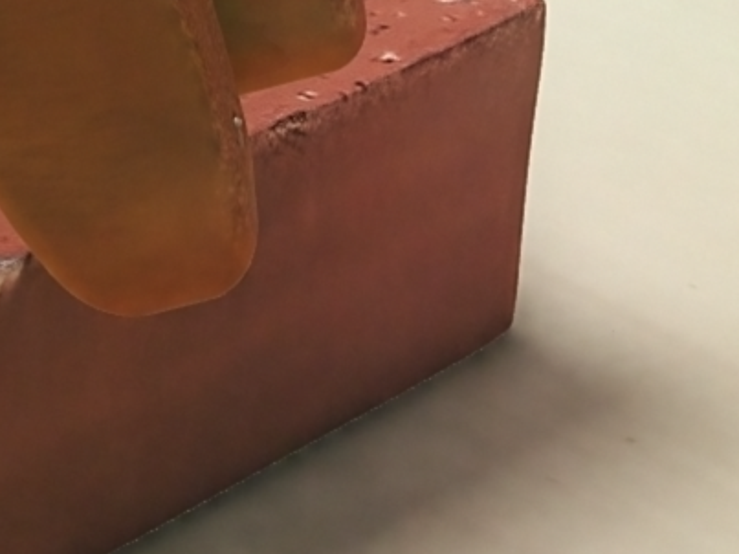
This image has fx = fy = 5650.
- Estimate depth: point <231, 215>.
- 0.574 m
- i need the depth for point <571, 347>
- 0.750 m
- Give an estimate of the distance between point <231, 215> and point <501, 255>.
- 0.171 m
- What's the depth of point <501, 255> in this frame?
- 0.743 m
